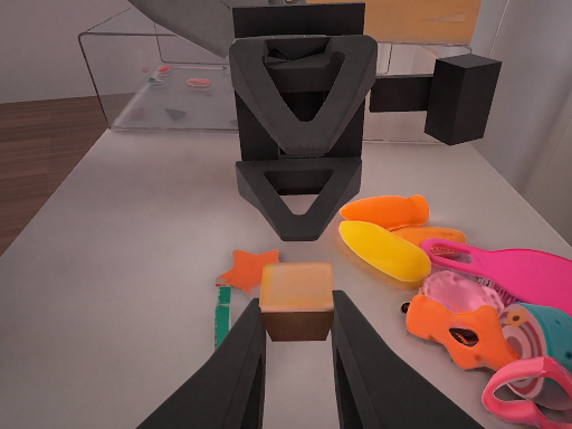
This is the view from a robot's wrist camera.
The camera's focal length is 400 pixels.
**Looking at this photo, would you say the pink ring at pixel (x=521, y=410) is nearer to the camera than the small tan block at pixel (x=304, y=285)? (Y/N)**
N

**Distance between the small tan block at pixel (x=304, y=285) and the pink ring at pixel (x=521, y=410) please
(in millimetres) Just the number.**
186

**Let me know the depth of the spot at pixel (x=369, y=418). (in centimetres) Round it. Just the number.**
6

